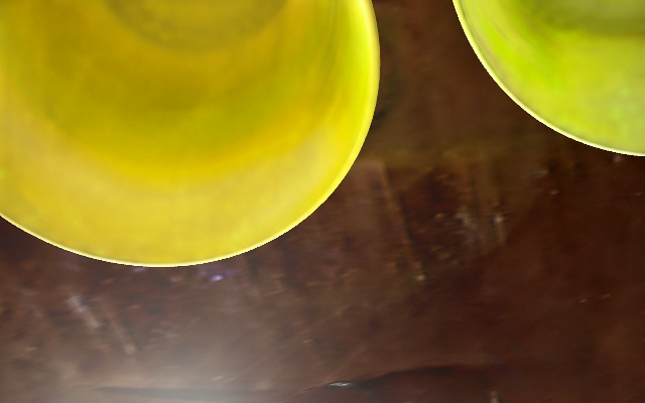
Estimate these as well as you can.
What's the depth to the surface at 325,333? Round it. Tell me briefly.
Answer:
11 inches from the camera.
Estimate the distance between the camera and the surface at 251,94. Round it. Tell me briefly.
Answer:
7 inches or so.
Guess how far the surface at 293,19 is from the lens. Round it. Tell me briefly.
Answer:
Looks like 7 inches.
